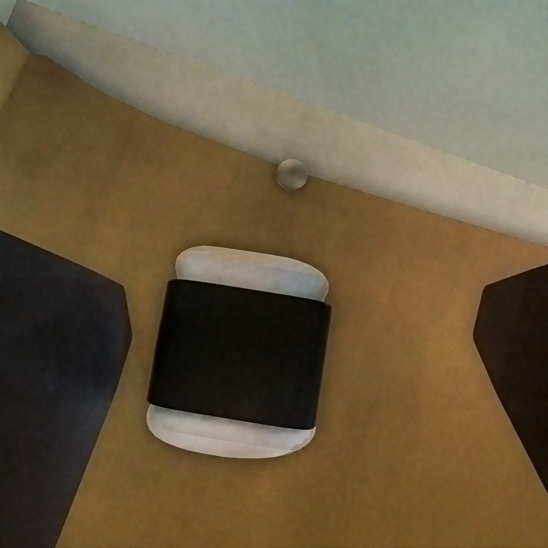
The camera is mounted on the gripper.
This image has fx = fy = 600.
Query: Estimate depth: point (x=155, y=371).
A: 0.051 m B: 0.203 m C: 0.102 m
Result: C
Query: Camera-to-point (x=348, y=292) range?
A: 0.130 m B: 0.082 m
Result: A
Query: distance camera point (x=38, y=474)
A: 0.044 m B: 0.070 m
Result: B
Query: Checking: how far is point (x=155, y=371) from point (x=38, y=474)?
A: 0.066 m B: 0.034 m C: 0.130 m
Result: B
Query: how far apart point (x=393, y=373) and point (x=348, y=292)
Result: 0.020 m
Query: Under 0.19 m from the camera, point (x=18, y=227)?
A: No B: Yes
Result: B
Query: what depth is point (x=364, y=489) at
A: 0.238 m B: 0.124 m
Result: B
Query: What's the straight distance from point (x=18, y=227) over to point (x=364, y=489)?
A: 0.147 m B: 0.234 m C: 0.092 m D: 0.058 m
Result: C
